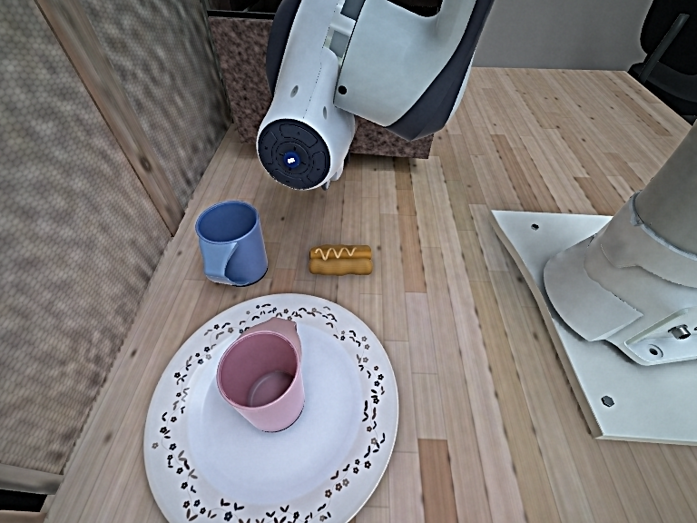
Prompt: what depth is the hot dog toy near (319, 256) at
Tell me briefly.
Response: Depth: 0.492 m.

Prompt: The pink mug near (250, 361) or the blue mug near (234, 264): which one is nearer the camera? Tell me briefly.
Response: The pink mug is the nearer one.

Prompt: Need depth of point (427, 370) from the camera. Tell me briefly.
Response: About 0.408 m from the camera.

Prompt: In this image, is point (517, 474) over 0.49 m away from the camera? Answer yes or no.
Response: No

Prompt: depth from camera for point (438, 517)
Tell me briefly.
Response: The depth is 0.317 m.

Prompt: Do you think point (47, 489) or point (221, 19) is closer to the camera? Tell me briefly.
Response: It looks like point (47, 489) is nearer.

